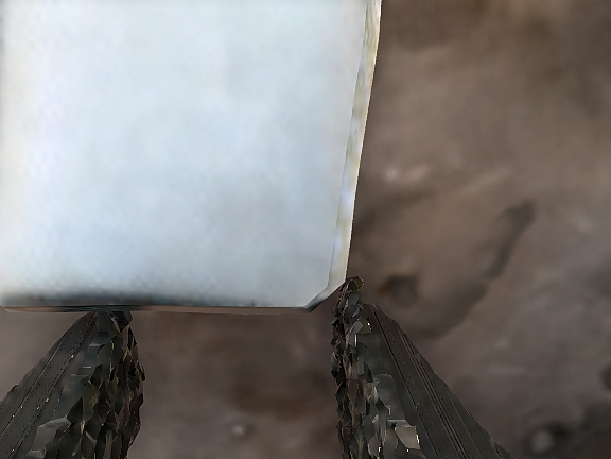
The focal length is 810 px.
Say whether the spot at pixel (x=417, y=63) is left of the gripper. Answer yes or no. No.
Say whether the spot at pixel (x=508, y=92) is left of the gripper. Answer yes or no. No.
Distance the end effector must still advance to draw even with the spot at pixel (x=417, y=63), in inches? 0.9 in.
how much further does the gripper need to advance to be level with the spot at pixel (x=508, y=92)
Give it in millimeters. 21 mm.
